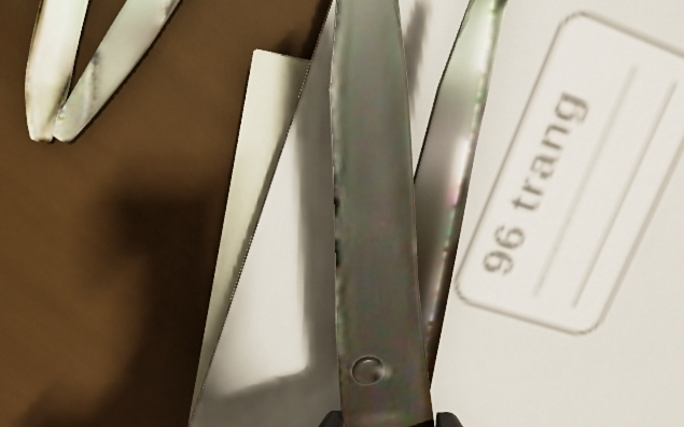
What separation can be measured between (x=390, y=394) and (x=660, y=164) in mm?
80

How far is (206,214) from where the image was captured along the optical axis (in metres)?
0.17

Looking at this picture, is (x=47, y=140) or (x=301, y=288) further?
(x=47, y=140)

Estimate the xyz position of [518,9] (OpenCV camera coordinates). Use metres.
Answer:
(0.035, -0.041, 0.114)

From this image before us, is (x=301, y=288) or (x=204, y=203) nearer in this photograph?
(x=301, y=288)

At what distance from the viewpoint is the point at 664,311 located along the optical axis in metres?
0.14

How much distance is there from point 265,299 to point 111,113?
6.8cm

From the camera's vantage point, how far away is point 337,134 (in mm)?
83

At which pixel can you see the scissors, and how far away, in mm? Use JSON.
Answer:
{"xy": [371, 155], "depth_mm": 84}

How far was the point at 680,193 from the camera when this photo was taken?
0.13 meters

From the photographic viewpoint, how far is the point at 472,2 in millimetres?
80

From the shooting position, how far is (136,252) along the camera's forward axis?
0.17m

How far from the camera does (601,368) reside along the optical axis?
14.0cm

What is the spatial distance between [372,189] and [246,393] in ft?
0.22

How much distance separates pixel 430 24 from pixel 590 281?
2.71 inches

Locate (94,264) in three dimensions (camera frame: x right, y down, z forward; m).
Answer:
(-0.070, 0.014, 0.171)

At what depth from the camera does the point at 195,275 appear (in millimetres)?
173
